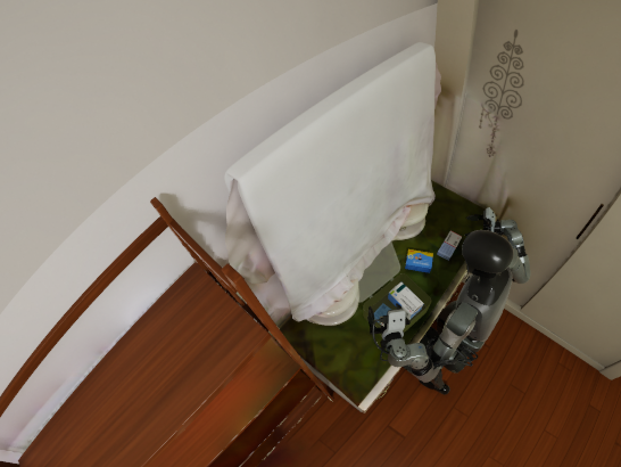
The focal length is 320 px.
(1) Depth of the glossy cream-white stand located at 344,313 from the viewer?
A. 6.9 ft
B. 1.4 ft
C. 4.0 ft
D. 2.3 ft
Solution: C
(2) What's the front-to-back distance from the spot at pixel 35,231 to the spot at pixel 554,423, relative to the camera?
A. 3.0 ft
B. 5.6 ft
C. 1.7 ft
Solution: A
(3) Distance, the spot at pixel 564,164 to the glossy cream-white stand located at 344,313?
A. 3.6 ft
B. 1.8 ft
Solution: A
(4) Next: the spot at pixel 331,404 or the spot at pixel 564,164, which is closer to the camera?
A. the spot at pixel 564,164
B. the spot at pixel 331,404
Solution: A
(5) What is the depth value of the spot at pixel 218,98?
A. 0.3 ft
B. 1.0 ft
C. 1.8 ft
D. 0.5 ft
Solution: C
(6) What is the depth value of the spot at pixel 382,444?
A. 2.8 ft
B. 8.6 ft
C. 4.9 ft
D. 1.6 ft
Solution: C
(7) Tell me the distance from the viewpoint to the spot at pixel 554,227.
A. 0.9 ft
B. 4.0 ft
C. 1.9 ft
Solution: B
